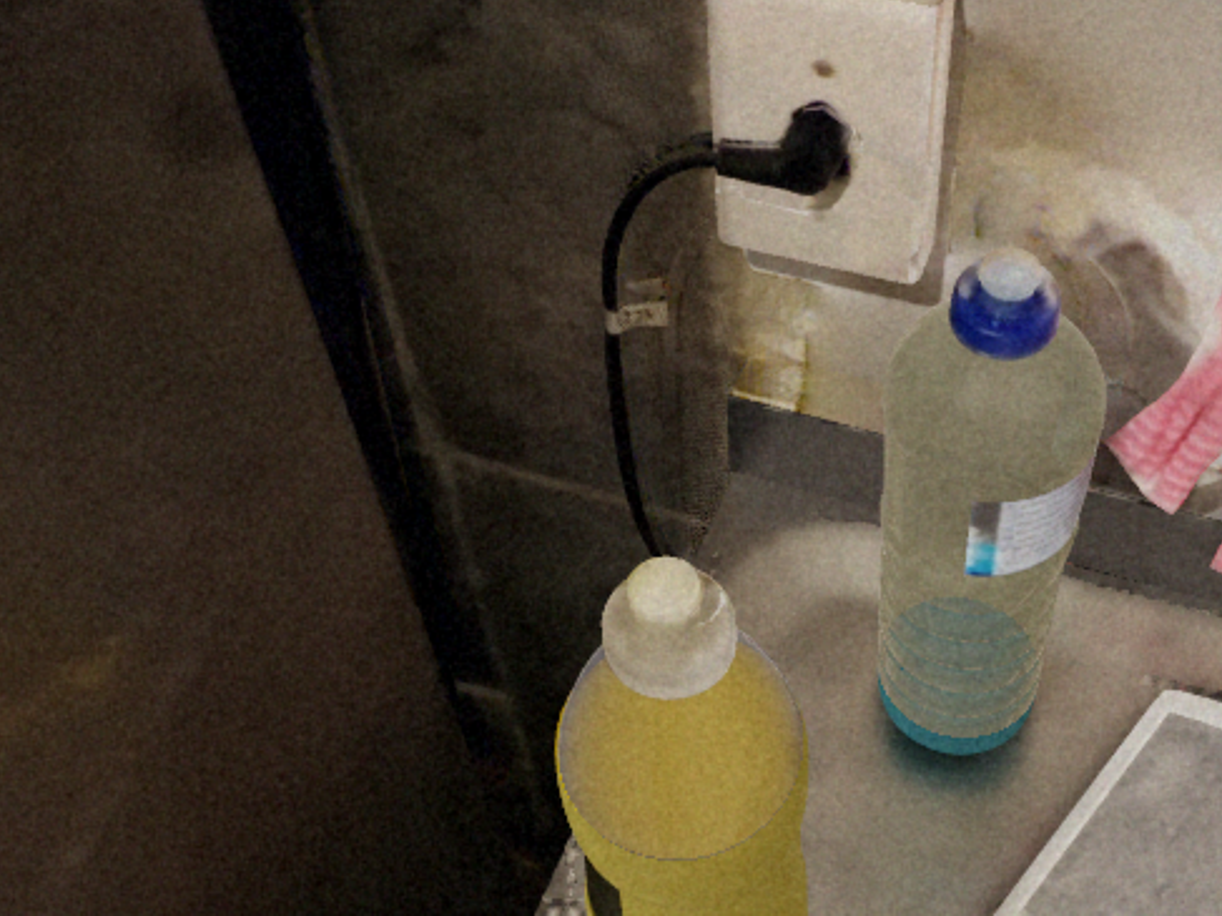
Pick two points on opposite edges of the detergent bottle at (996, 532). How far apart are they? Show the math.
True size ≈ 5.7 cm
Edges: (880, 517), (1073, 543)
Size in pixels = √((1073 - 880)² + (543 - 517)²) = 195 px
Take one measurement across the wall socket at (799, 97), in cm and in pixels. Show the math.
True size ≈ 7.4 cm
Edges: (710, 90), (945, 111)
Size in pixels = √((945 - 710)² + (111 - 90)²) = 236 px
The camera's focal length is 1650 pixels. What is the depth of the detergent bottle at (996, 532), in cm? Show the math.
Distance from the camera = focal length · true size / size in pixels = 1650 · 5.7 / 195 = 48.2 cm
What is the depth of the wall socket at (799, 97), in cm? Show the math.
Distance from the camera = focal length · true size / size in pixels = 1650 · 7.4 / 236 = 51.7 cm
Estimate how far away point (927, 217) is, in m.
0.537
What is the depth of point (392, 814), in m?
0.643
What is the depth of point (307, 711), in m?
0.551
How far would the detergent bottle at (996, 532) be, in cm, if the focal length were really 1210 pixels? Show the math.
Distance from the camera = focal length · true size / size in pixels = 1210 · 5.7 / 195 = 35.4 cm
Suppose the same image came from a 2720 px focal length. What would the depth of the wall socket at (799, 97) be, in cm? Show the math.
Distance from the camera = focal length · true size / size in pixels = 2720 · 7.4 / 236 = 85.3 cm
